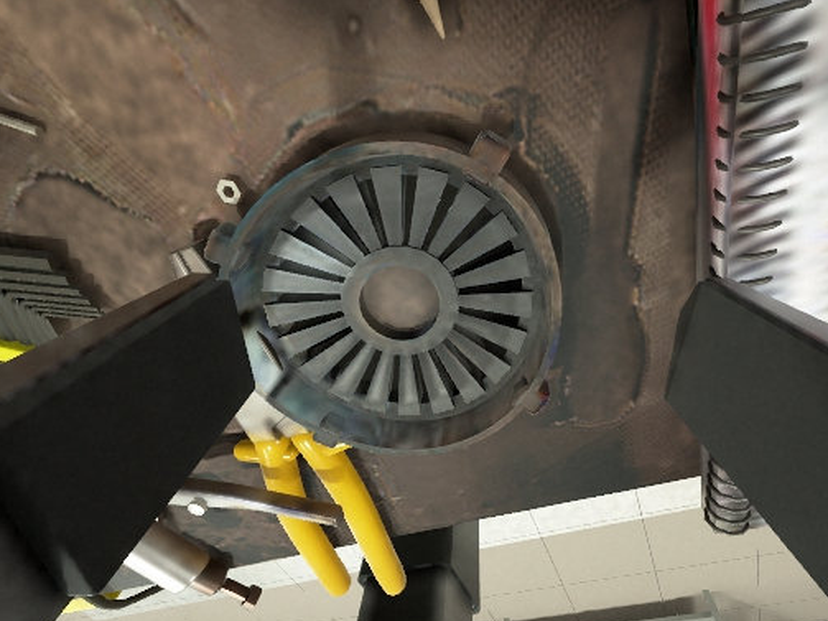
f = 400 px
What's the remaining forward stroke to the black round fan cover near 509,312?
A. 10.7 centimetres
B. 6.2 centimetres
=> B. 6.2 centimetres
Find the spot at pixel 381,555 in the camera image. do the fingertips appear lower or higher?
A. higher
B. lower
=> A. higher
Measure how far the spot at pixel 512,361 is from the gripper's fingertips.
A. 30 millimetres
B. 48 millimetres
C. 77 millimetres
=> C. 77 millimetres
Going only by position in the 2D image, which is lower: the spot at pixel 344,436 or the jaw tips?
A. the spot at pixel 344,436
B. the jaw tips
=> A. the spot at pixel 344,436
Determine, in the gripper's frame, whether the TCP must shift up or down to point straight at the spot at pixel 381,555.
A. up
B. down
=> B. down
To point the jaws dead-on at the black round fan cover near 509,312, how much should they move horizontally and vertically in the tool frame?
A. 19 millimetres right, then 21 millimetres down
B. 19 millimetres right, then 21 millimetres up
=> A. 19 millimetres right, then 21 millimetres down
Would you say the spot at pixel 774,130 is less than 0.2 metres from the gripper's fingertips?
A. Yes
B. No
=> A. Yes
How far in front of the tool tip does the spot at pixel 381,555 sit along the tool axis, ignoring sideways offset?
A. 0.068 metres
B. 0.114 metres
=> A. 0.068 metres
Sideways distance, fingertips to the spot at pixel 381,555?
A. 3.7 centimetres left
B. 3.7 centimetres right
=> A. 3.7 centimetres left
